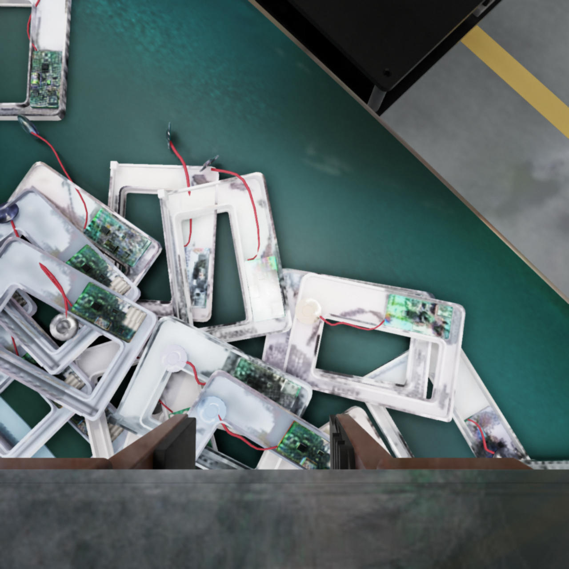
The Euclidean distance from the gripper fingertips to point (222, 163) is 7.2 in.
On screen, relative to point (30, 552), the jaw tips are higher.
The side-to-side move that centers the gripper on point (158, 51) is 2.9 in left.
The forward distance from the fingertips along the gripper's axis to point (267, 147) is 4.3 in.
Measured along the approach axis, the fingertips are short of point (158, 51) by 4.3 in.
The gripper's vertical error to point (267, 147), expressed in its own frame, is 6.0 in up.
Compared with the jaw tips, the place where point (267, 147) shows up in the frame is higher.
